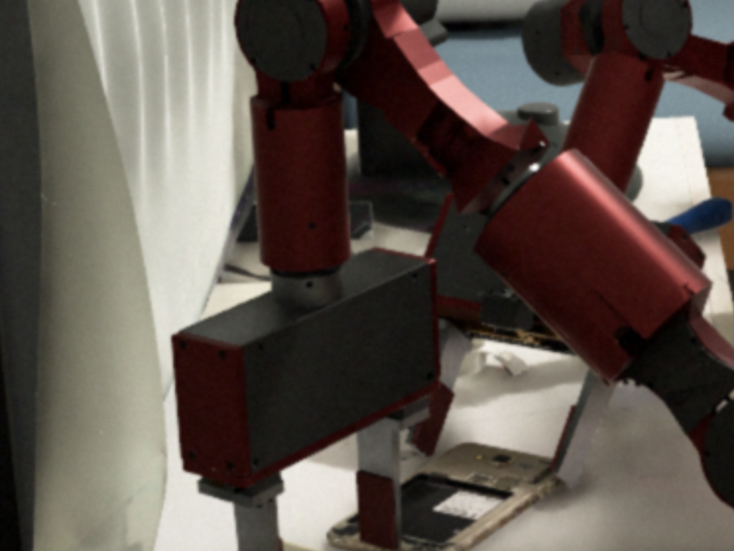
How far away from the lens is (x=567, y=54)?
1602mm

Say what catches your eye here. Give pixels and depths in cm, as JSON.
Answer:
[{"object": "blue handled screwdriver", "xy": [709, 211], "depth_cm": 191.3}]

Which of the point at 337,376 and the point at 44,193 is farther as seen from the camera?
the point at 337,376

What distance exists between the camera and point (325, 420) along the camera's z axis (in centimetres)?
129.8

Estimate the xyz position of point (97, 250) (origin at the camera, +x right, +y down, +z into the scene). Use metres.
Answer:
(-0.119, -0.011, 1.130)

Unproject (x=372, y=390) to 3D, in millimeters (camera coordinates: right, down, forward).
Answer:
(3, 60, 1325)

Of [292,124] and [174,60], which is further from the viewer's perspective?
[174,60]

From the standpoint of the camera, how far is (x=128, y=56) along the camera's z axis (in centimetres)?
138.7

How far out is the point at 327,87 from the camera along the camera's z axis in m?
1.261

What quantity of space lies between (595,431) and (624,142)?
0.179 m

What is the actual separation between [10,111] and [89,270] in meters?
0.108

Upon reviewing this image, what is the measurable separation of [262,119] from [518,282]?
149 mm

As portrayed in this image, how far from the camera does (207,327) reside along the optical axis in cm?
126.5

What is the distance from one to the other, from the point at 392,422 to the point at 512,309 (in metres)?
0.149

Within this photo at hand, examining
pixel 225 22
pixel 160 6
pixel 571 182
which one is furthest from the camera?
pixel 225 22

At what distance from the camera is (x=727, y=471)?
4.006ft

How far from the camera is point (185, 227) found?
1.597 metres

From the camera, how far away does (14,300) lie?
119.9 centimetres
